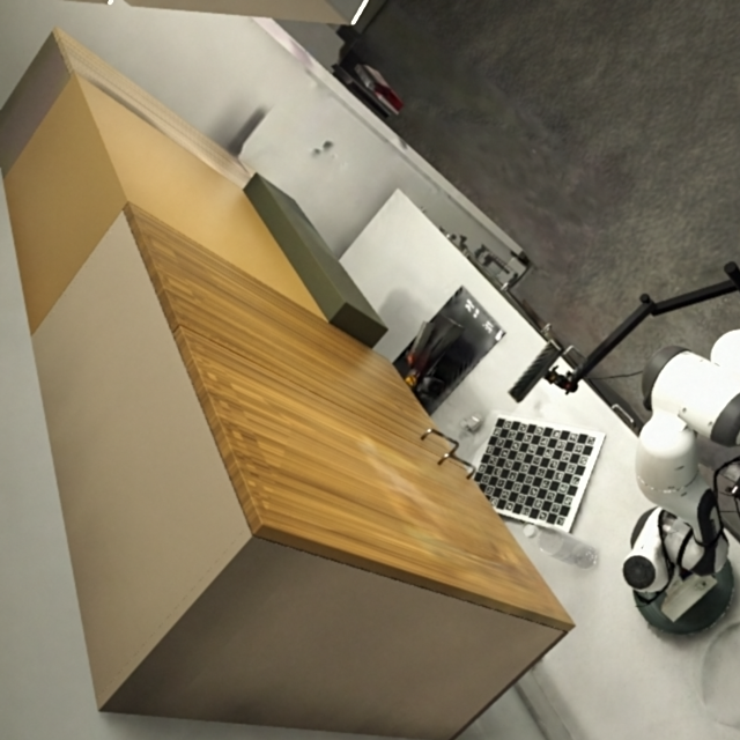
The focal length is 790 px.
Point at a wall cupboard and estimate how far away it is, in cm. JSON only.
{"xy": [253, 620], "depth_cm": 104.8}
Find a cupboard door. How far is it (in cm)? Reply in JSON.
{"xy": [296, 474], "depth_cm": 111.5}
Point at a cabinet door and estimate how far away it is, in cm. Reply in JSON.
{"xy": [238, 296], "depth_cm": 156.2}
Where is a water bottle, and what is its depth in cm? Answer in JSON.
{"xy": [546, 541], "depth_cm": 188.5}
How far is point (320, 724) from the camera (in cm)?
129.9
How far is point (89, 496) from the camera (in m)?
1.231
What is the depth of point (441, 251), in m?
2.862
